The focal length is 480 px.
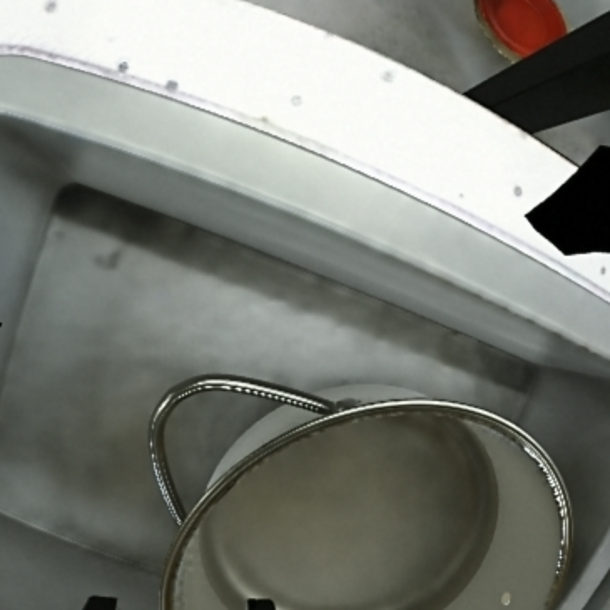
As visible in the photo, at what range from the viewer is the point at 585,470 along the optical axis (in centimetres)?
15.4

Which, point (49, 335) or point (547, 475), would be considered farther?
point (49, 335)

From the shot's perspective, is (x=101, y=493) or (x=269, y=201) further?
(x=101, y=493)

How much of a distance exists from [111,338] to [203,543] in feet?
0.287

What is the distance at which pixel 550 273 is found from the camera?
4.43 inches

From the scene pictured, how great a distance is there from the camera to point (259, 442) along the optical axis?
0.447 feet

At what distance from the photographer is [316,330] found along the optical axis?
17.4cm

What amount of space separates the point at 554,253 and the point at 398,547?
0.134 metres

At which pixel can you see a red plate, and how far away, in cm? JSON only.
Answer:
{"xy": [525, 5], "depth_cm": 67.7}

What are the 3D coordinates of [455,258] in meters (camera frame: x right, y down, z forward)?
(0.035, -0.010, 0.107)

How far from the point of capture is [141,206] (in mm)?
155

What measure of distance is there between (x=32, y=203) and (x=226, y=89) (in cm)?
8.2

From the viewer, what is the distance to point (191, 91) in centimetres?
9.3

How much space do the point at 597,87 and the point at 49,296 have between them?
1.689 feet

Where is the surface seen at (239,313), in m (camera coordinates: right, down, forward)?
(-0.023, 0.003, 0.168)

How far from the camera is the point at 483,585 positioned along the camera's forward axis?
0.533ft

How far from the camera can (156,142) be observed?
0.091 m

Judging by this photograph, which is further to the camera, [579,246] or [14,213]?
[14,213]
